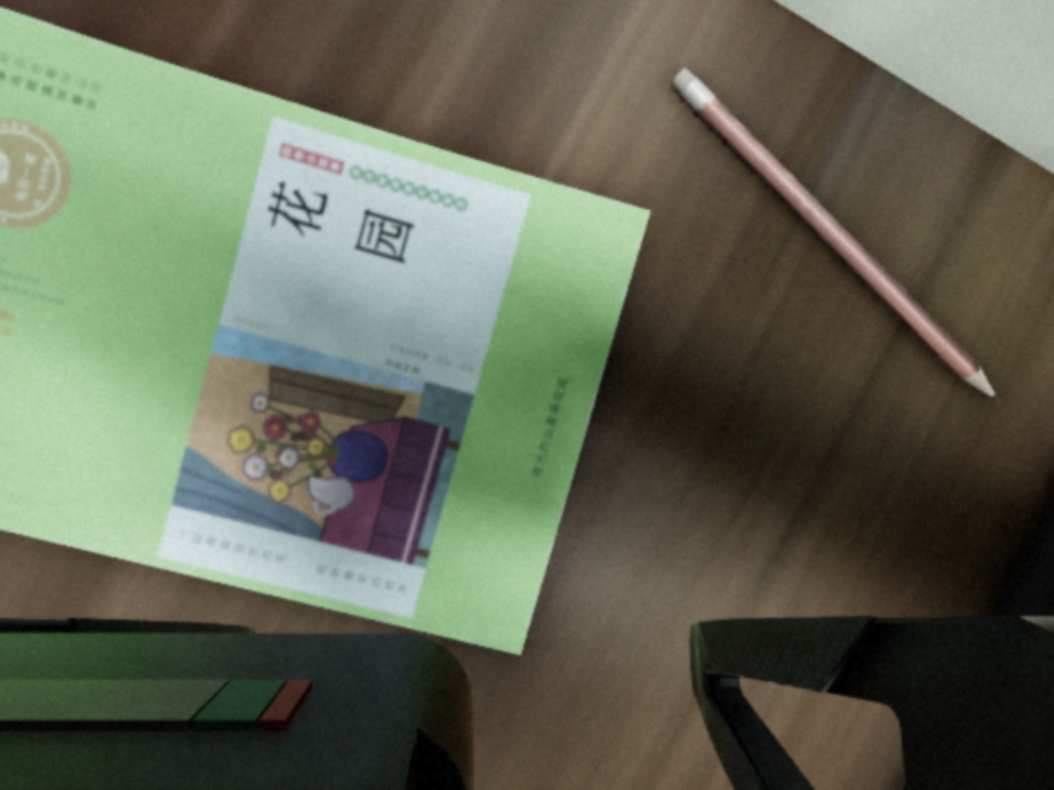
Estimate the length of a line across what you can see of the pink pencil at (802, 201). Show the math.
Real size ≈ 18.3 cm
Endpoints: (677, 74), (999, 402)
Size in pixels = √((999 - 677)² + (402 - 74)²) = 460 px
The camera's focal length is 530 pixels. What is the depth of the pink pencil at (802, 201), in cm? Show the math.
Distance = focal length × real size / size in pixels = 530 × 18.3 / 460 = 21.1 cm
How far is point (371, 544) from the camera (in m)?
0.187
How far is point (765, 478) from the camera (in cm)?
21.1
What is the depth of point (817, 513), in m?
0.212
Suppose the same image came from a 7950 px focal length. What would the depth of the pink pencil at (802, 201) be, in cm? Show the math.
Distance = focal length × real size / size in pixels = 7950 × 18.3 / 460 = 316.3 cm
